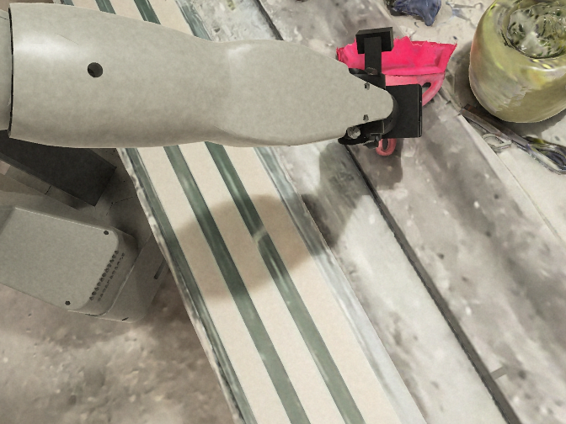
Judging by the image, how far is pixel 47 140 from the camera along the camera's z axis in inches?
15.23

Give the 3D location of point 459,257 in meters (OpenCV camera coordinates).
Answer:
(0.246, 0.064, 0.727)

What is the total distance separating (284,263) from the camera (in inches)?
30.15

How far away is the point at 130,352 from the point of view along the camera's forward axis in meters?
1.558

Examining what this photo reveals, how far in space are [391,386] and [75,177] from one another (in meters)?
0.953

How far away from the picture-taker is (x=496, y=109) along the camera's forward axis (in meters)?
0.751

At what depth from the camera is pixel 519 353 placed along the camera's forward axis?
67.9 cm

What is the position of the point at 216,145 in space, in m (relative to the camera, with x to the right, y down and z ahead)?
(-0.106, -0.107, 0.842)

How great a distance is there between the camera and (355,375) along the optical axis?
2.307 ft

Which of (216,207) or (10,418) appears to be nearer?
(216,207)

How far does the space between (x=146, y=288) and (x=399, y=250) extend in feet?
2.930

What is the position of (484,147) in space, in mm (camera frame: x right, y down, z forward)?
(287, -92, 740)

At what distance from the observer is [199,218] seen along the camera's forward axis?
816mm

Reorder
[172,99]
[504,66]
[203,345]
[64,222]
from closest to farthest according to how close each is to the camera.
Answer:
1. [172,99]
2. [504,66]
3. [203,345]
4. [64,222]

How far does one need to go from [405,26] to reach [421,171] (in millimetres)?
261

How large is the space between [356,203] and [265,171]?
14.9cm

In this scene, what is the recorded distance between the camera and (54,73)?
35.4cm

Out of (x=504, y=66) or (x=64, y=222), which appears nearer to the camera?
(x=504, y=66)

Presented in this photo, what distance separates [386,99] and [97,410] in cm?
138.2

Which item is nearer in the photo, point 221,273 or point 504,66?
point 504,66

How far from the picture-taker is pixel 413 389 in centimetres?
70.4

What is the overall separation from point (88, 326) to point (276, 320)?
105.6 centimetres

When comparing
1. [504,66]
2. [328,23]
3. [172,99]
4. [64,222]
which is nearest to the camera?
[172,99]
